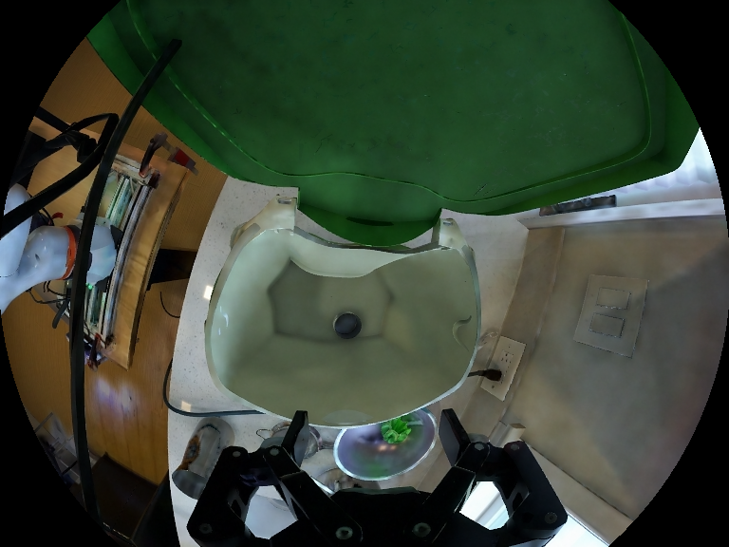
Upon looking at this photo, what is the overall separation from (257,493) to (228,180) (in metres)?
0.679

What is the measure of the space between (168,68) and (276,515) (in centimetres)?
107.6

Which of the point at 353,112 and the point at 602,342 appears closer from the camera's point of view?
the point at 353,112

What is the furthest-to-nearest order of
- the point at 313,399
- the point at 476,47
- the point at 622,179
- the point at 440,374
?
the point at 440,374, the point at 313,399, the point at 622,179, the point at 476,47

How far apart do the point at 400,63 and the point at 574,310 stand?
1.583 feet

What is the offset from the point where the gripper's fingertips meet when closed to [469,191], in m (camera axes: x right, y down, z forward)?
(0.074, -0.156, 0.022)

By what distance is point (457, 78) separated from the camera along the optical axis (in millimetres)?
86

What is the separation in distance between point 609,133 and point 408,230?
0.538 feet

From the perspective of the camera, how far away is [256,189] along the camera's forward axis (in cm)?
37.6

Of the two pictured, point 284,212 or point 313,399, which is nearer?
point 284,212

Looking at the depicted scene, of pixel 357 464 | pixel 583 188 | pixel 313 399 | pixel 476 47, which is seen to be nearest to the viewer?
pixel 476 47

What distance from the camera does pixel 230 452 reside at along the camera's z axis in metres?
0.087

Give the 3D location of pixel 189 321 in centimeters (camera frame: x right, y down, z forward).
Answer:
(-30.4, 8.3, 36.0)

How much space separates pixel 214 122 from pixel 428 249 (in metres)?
0.175

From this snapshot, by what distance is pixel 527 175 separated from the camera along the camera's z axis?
14.3 centimetres

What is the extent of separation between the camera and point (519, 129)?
0.109 m

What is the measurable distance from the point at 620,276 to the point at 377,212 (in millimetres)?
434

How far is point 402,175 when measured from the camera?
15.8cm

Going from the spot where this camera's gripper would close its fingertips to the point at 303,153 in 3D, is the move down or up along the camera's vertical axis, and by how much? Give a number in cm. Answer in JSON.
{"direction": "up", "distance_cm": 16.8}

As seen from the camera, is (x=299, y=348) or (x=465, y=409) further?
(x=465, y=409)

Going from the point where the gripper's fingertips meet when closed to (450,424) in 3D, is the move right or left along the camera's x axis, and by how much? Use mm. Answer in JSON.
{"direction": "right", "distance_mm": 42}

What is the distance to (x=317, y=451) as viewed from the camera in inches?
16.52

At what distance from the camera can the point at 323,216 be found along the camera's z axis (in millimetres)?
182

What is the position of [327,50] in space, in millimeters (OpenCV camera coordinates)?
(-15, -92, 75)

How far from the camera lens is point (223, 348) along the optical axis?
205 millimetres

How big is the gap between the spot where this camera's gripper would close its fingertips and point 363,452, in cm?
38.8

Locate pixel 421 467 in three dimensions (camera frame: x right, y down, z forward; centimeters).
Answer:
(14.4, 48.8, 49.2)
